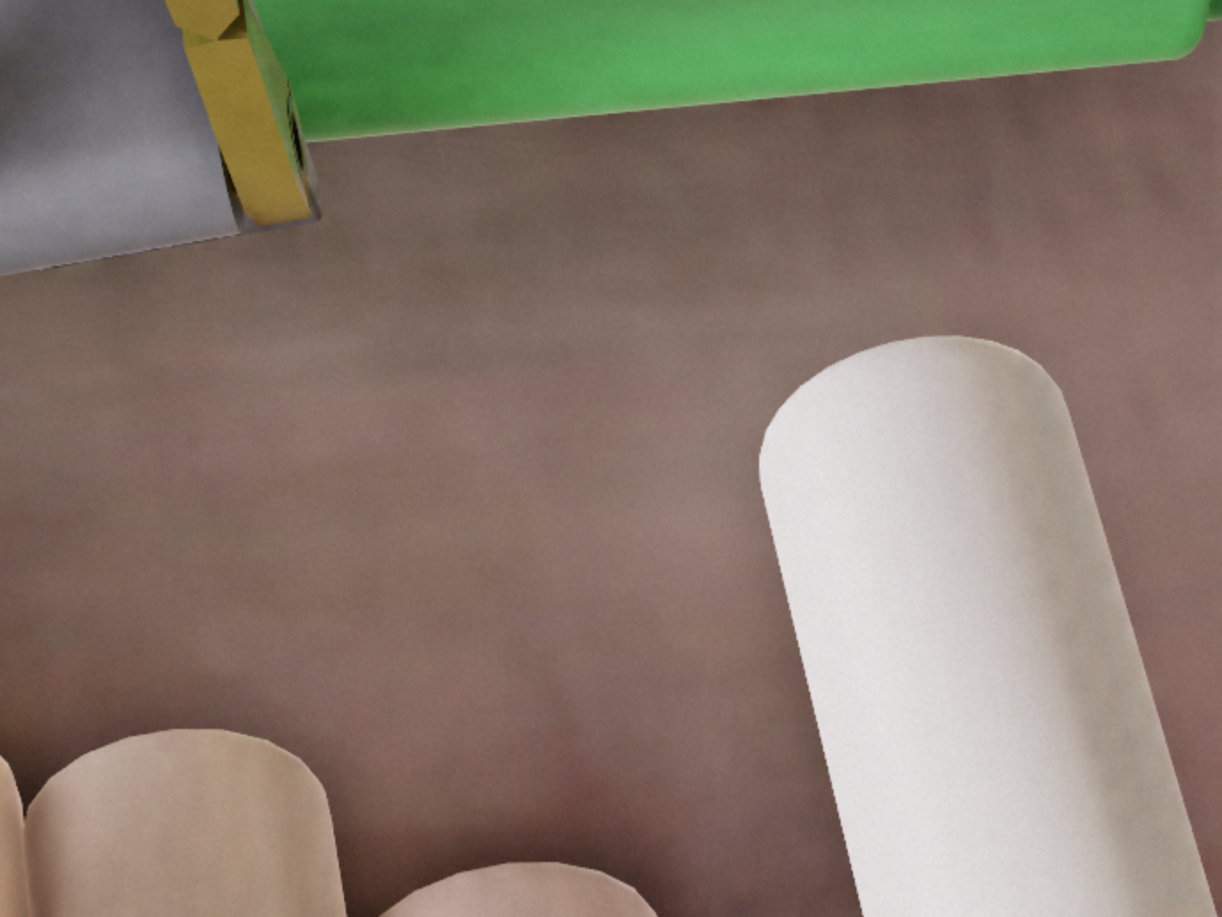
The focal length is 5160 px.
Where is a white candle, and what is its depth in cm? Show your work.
Location: (960, 506)
Opposite edges: (810, 690), (1127, 610)
Size in pixels = √((1127 - 810)² + (690 - 610)²) = 327 px
True size ≈ 2.3 cm
Depth = focal length · true size / size in pixels = 5160 · 2.3 / 327 = 36.3 cm
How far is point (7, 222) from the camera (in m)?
0.336
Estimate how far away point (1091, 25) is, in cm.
41.2
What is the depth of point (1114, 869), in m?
0.344
